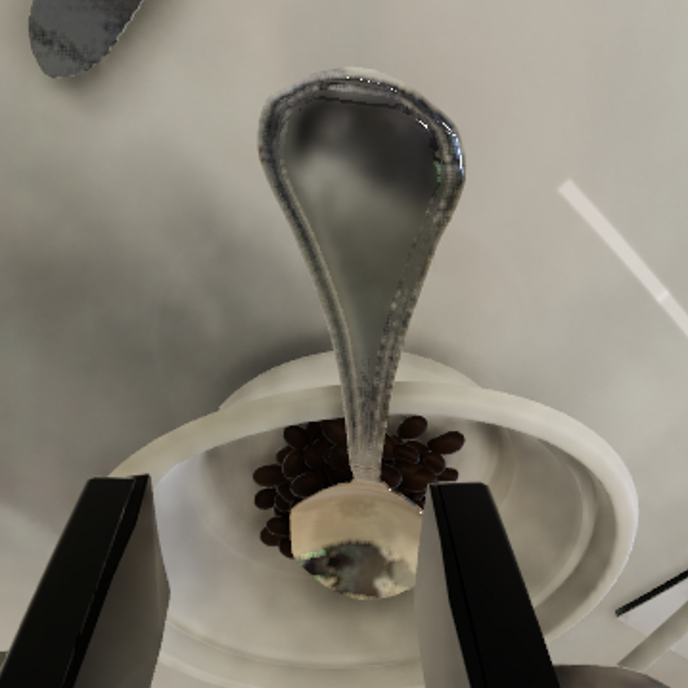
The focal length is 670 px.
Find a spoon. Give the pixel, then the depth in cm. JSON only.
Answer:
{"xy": [344, 184], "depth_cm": 7.4}

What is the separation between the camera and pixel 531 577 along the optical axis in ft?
0.686

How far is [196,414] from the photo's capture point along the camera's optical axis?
0.210 m

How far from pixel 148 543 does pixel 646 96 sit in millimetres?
150

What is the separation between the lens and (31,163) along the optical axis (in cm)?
15.5

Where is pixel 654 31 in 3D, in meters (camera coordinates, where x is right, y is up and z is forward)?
(0.076, 0.074, 0.138)

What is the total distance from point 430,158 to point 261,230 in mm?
106

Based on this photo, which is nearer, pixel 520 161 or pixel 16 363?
pixel 520 161

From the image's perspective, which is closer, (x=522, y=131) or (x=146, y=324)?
(x=522, y=131)

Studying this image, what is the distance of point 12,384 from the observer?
0.660 feet

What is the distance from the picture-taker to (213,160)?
158 mm

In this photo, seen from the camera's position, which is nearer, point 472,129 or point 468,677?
point 468,677

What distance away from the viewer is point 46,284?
178 mm

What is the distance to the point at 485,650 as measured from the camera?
0.168ft

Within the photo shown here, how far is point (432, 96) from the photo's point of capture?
14.9 centimetres

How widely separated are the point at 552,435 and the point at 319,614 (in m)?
0.137

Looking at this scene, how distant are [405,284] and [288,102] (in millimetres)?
33

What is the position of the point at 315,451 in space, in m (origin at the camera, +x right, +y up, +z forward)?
(-0.009, -0.032, 0.202)
